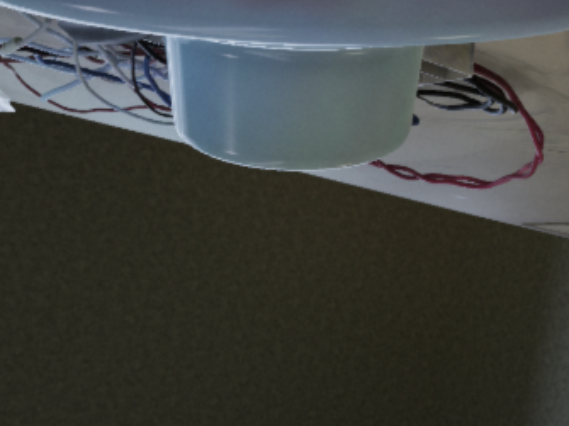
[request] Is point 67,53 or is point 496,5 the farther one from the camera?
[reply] Point 67,53
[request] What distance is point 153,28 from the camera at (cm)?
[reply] 12.4 cm
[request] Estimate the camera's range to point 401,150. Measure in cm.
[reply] 137.7 cm
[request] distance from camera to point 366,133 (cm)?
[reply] 16.8 cm
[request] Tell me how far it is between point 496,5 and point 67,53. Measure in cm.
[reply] 80.4 cm
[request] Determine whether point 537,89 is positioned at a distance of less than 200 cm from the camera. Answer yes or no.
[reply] Yes
